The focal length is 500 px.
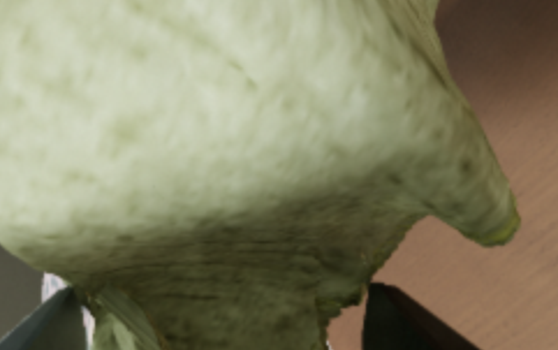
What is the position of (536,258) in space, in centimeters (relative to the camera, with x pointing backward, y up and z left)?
(-26.1, -3.6, -11.4)

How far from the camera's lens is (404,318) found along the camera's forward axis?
81 millimetres

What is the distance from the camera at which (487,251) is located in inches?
11.00

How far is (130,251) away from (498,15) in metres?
0.23

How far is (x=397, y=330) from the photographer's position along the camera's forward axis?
0.275 ft

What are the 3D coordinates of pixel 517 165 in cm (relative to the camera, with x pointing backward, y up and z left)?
(-25.6, 0.6, -10.7)

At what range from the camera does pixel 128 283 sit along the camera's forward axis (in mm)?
76

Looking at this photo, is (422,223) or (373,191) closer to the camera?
(373,191)

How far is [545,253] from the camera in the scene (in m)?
0.26

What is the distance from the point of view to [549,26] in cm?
22.8

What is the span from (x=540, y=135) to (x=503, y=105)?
20mm

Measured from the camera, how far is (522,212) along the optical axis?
260 mm

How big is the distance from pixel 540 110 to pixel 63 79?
0.792 feet

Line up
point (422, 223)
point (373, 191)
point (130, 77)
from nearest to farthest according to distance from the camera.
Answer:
point (130, 77) → point (373, 191) → point (422, 223)

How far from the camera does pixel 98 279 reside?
6.9cm

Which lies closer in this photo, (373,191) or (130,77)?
(130,77)
